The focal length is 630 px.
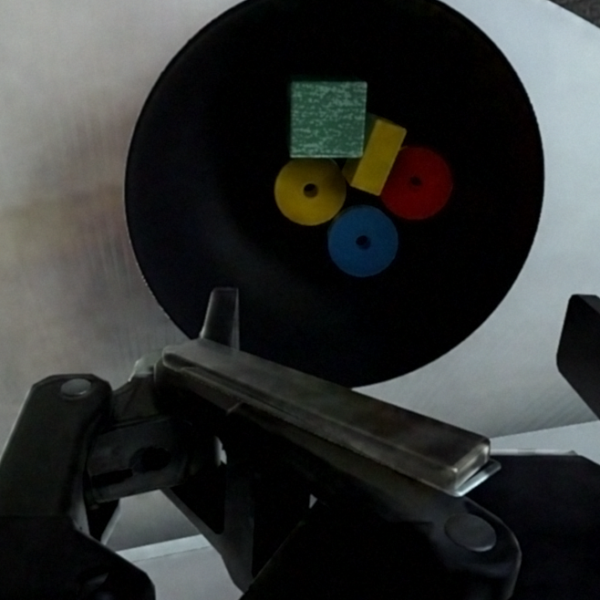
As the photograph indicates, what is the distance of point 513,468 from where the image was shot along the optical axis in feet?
0.322

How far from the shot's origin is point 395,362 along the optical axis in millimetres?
296

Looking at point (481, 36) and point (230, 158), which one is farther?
point (230, 158)

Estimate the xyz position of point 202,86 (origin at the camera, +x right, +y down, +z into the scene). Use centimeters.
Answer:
(-4.3, -9.5, 27.2)

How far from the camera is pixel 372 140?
280mm

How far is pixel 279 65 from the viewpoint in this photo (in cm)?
28.7

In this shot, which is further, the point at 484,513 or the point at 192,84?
the point at 192,84

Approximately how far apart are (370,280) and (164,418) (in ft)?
0.759

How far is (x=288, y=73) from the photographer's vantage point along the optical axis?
291mm

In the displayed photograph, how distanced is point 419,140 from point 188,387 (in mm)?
237

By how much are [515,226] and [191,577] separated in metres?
0.229

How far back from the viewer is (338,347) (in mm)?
311

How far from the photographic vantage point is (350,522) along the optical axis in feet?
0.264

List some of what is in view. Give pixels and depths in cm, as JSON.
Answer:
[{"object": "yellow disc", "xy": [286, 195], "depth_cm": 30.2}, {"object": "blue wheel", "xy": [344, 236], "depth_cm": 31.1}, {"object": "red disc", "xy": [422, 202], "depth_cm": 30.2}, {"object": "green block", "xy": [335, 104], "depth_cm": 26.7}]

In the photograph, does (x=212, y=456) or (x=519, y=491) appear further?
(x=212, y=456)

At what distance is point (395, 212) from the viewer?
0.307m

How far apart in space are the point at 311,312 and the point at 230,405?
22.6 centimetres

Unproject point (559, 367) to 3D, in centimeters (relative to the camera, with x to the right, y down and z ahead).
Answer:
(6.8, 1.7, 16.8)
